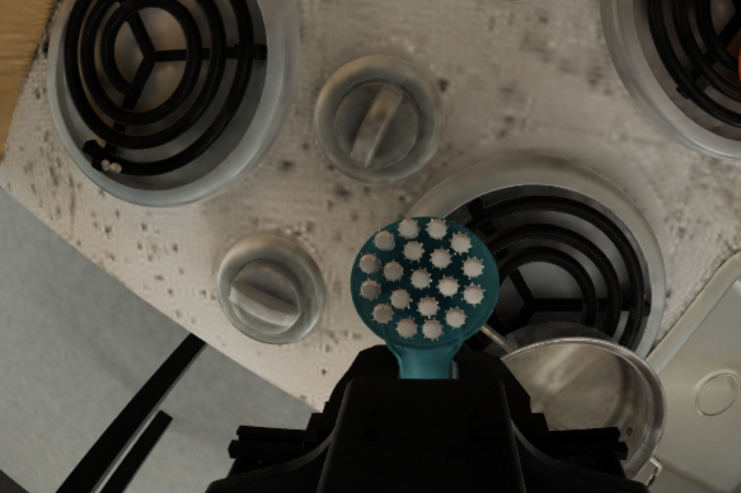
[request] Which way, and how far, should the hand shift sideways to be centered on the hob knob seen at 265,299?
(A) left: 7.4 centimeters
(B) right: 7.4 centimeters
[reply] A
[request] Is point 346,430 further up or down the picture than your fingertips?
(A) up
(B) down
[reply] B
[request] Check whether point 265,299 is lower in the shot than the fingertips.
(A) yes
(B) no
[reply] B
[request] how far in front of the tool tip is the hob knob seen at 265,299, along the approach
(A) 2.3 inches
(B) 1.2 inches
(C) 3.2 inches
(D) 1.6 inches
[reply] A
